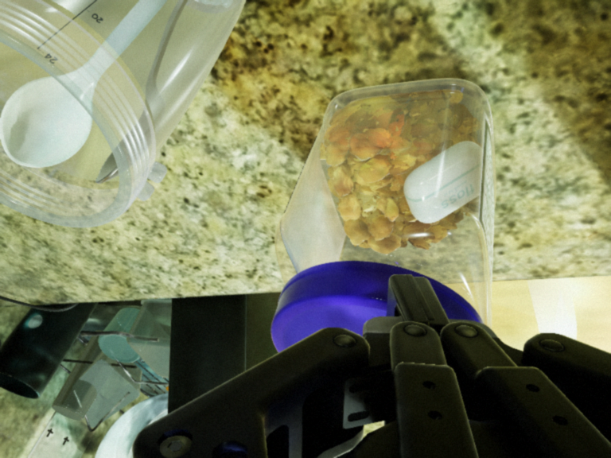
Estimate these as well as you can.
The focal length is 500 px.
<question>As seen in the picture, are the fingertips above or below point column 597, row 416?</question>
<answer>Above.</answer>
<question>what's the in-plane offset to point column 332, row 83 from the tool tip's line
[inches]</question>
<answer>0.8 inches to the left, then 2.8 inches up.</answer>
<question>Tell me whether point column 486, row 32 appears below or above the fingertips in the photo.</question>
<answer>Above.</answer>
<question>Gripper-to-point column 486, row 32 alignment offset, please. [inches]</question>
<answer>2.7 inches to the right, then 4.0 inches up.</answer>
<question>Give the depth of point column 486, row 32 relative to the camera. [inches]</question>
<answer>11.7 inches.</answer>
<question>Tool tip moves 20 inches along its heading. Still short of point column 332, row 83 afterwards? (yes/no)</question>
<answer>No.</answer>
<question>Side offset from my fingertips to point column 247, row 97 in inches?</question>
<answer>3.3 inches to the left.</answer>
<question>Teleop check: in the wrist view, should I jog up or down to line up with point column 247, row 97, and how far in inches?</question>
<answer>2.4 inches up.</answer>
